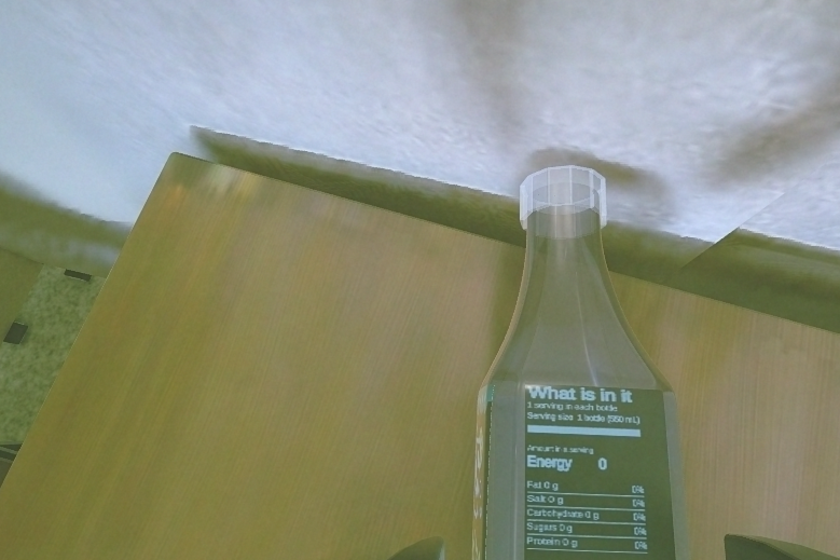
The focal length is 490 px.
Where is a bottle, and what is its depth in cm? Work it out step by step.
Pixel: (575, 373)
Edges: (482, 384), (669, 384)
Size in the image = 669 − 482 = 187 px
Real size ≈ 6.1 cm
Depth = focal length × real size / size in the image = 490 × 6.1 / 187 = 16.0 cm
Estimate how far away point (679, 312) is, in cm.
22.9
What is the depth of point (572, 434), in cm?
15.0
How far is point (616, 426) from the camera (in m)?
0.151
